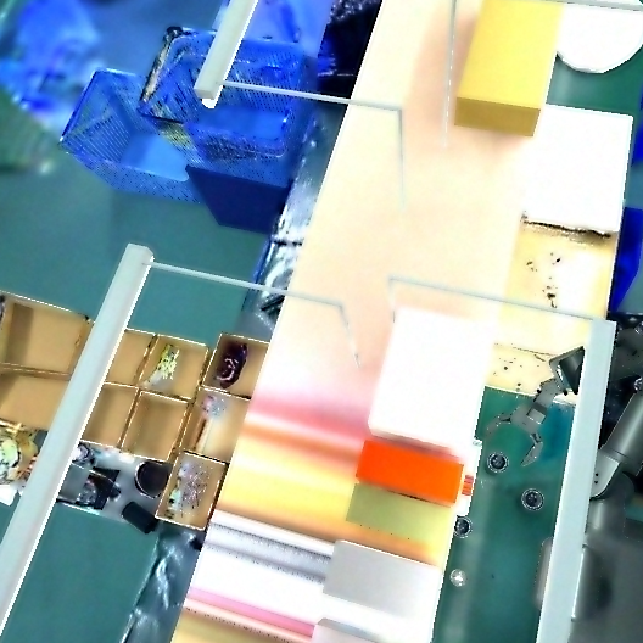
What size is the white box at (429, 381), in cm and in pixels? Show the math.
Physical size ≈ 28.7 cm
Edges: (416, 445), (444, 315)
Size in pixels = √((444 − 416)² + (445 − 315)²) = 133 px
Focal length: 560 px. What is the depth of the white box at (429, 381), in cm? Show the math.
Depth = focal length × physical size ÷ size in pixels = 560 × 28.7 ÷ 133 = 120.8 cm
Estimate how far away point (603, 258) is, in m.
1.910
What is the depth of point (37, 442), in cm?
191.8
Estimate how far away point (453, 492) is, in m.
1.126
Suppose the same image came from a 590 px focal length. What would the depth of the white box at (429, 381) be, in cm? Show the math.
Depth = focal length × physical size ÷ size in pixels = 590 × 28.7 ÷ 133 = 127.3 cm
